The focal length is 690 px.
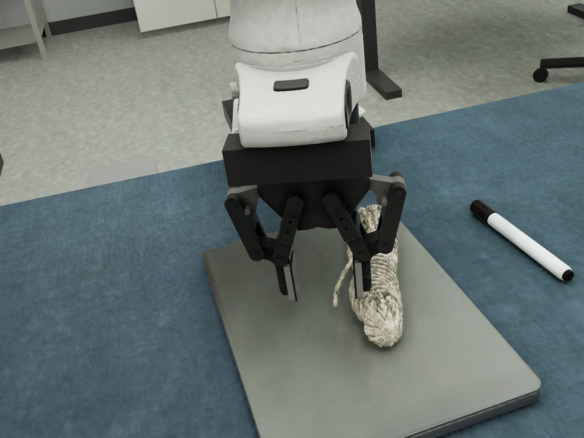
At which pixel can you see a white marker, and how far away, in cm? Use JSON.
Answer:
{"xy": [528, 242], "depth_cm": 67.5}

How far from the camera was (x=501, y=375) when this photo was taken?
20.96 inches

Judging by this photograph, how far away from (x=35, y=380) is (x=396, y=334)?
1.047 ft

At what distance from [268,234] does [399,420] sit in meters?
0.287

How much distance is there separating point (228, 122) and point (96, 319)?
42.5cm

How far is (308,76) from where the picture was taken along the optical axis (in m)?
0.420

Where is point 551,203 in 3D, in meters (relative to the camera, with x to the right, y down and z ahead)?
(0.283, -0.017, 0.754)

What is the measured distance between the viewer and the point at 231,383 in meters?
0.580

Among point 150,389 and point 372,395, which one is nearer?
point 372,395

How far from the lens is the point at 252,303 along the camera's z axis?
643 mm

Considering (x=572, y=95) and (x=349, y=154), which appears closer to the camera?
(x=349, y=154)

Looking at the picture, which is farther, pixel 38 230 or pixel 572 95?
pixel 572 95

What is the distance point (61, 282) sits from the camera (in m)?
0.736

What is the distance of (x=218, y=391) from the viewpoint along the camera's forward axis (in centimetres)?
57.4

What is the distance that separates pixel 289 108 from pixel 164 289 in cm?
35.5

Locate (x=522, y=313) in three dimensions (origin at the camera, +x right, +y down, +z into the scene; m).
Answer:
(0.203, 0.083, 0.611)

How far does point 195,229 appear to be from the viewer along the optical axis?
2.606ft

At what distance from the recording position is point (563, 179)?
2.597 ft
